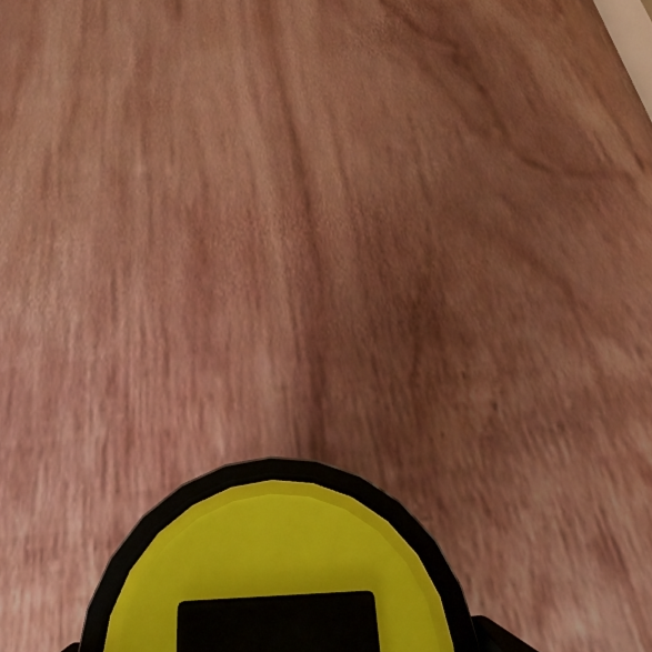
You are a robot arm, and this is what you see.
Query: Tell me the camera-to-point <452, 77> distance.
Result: Approx. 23.1 centimetres.
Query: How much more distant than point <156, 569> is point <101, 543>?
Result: Approx. 5.3 centimetres.
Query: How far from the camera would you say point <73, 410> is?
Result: Approx. 15.8 centimetres.
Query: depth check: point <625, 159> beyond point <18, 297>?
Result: Yes.
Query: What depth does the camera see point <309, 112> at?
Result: Approx. 21.7 centimetres.
